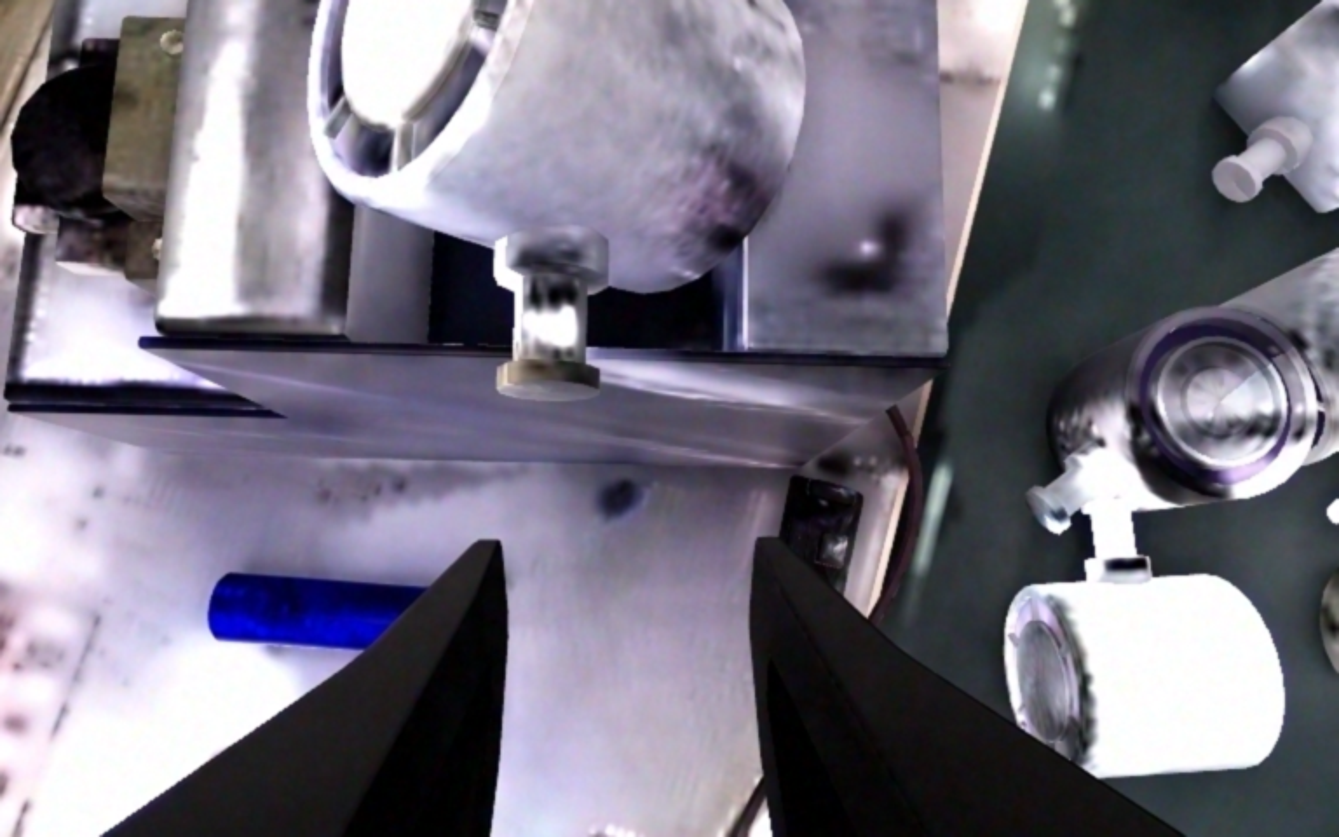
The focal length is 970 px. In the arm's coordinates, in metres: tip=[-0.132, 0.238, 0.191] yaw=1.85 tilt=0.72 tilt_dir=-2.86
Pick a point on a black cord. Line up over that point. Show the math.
Black cord: pixel (897, 571)
Where the gripper would land: (630, 578)
Gap right in the image ≈ 0.076 m
Gap up in the image ≈ 0.001 m
Image right, in the arm's axes = (cos(yaw), sin(yaw)) = (cos(1.85), sin(1.85)) = (-0.276, 0.961)
Image up, in the arm's axes = (-sin(yaw), cos(yaw)) = (-0.961, -0.276)
Move = gap right × image right + gap up × image up = 0.076 × (-0.276, 0.961) + 0.001 × (-0.961, -0.276) = (-0.022, 0.073) m
New position = tip + move = (-0.132, 0.238) + (-0.022, 0.073) = (-0.154, 0.311) m
Length of the move = √((-0.022)² + 0.073²) = 0.076 m
Lined up already (within 0.02 m)? 0.076 ≥ 0.02, so no
